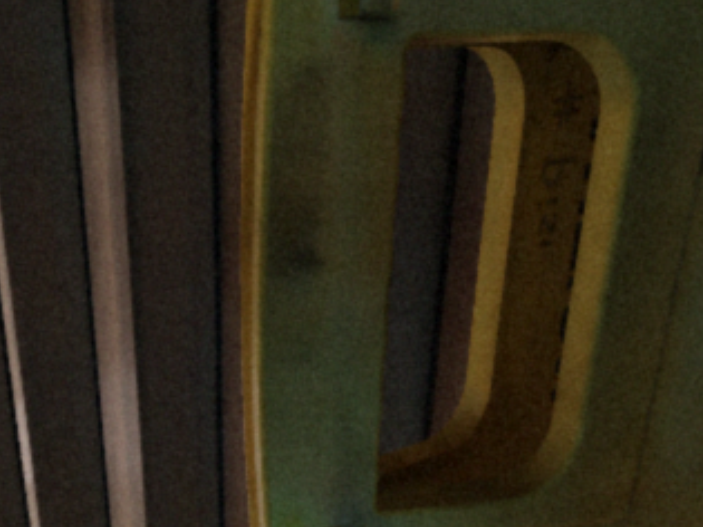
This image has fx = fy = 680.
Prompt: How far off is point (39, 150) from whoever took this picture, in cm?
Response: Looks like 111.7 centimetres.

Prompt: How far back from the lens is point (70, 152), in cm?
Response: I'd say 114.6 centimetres.

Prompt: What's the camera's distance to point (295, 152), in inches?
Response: I'd estimate 6.4 inches.

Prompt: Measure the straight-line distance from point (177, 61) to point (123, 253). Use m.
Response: Somewhere around 0.277 metres.

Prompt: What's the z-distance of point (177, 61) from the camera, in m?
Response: I'd estimate 0.928 metres.

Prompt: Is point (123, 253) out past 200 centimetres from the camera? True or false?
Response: false

